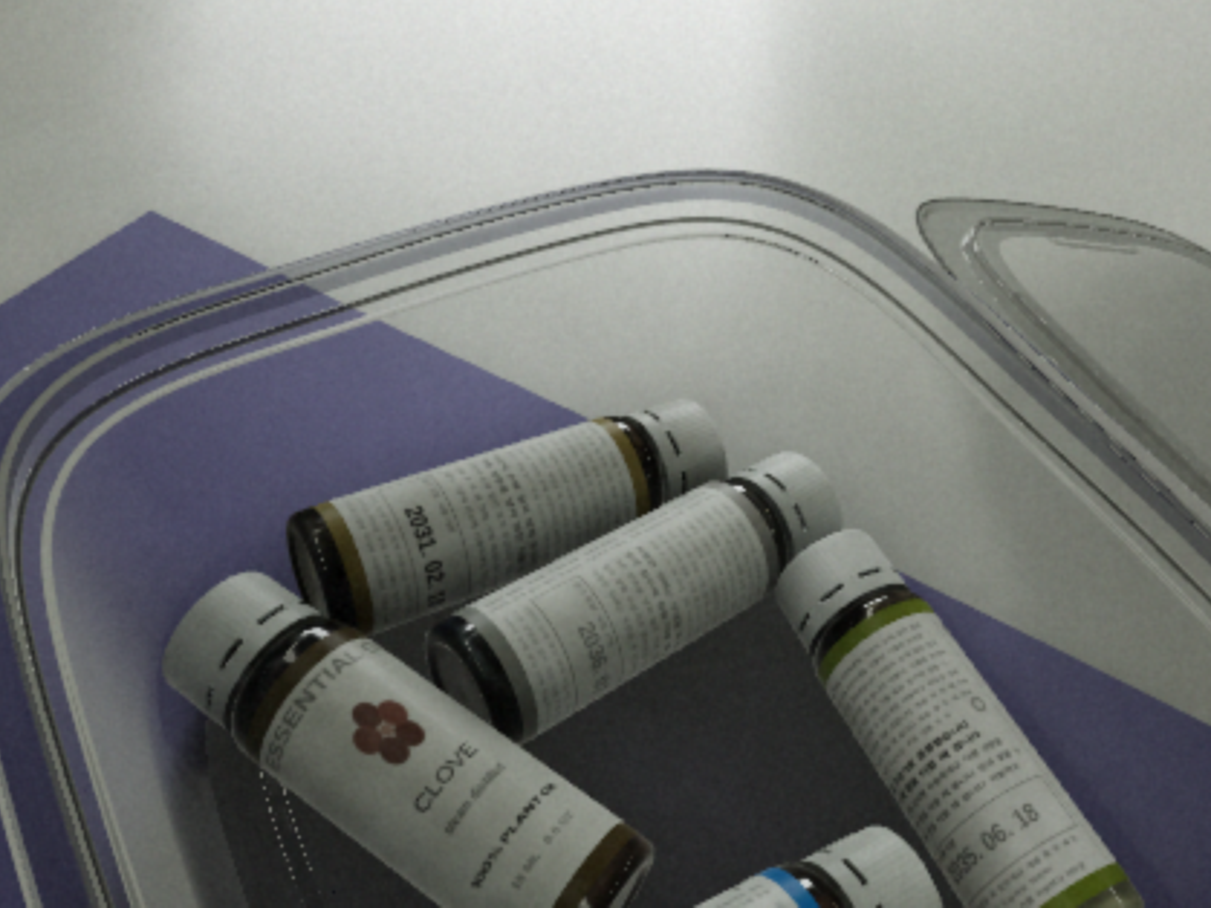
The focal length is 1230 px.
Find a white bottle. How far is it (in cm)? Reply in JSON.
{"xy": [614, 628], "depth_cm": 20.0}
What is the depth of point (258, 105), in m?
0.32
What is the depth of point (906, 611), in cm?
21.2
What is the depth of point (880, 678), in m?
0.21
